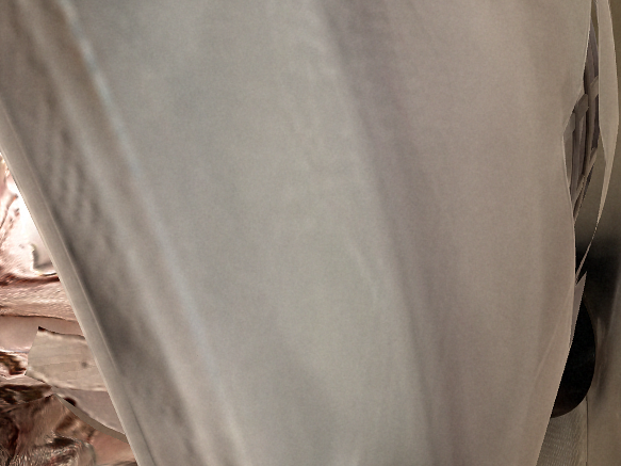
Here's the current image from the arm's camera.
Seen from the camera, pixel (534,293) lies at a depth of 11.2 cm.
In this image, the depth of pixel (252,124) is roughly 6.1 cm.
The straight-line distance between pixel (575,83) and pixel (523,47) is 3.3 cm.
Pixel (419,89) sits 9.1 cm from the camera.
